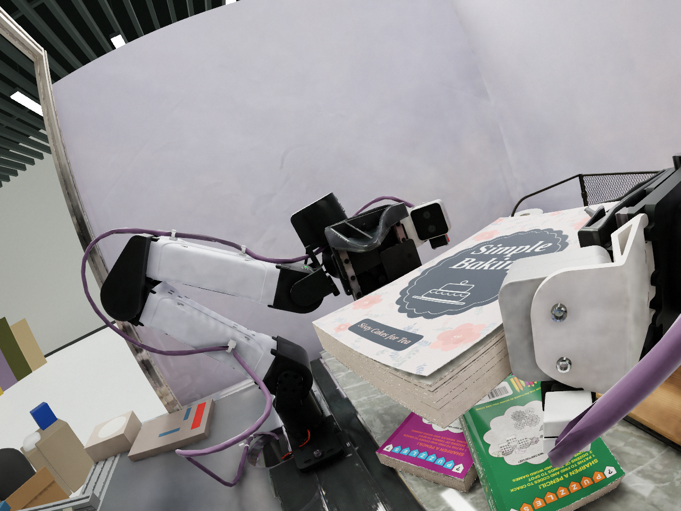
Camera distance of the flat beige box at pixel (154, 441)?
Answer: 58.9 cm
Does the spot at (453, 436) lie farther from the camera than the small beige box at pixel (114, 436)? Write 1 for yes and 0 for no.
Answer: 0
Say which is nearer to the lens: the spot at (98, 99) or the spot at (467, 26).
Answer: the spot at (98, 99)
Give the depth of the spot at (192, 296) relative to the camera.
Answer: 73.6 cm
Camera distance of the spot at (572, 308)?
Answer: 9.2 cm
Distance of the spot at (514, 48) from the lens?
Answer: 70.6 cm
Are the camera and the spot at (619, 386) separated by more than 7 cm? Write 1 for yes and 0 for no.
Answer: 0
